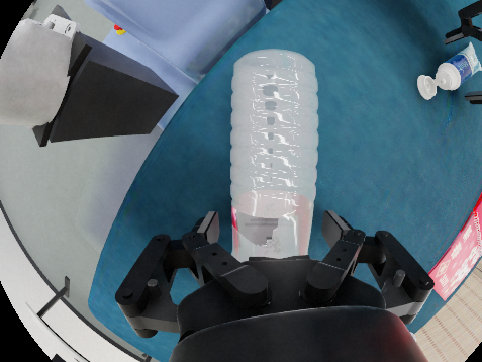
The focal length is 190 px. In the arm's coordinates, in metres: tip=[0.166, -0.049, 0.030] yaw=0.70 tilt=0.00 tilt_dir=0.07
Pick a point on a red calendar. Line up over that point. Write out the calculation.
Red calendar: at (465, 243)
Where the gripper would land: (269, 208)
Error right in the picture: about 0.380 m
Error up in the picture: about -0.103 m
Picture right, in the arm's axes = (cos(yaw), sin(yaw)) = (cos(0.70), sin(0.70)) = (0.765, 0.644)
Picture up, in the arm's axes = (-sin(yaw), cos(yaw)) = (-0.644, 0.765)
Move = error right * picture right + error up * picture up = 0.380 * (0.765, 0.644) + (-0.103) * (-0.644, 0.765) = (0.357, 0.166) m
Goal = tip + move = (0.166, -0.049) + (0.357, 0.166) = (0.523, 0.117) m
Length of the move = sqrt(0.357^2 + 0.166^2) = 0.394 m
Already lined up (within 0.02 m)? 0.394 >= 0.02, so no
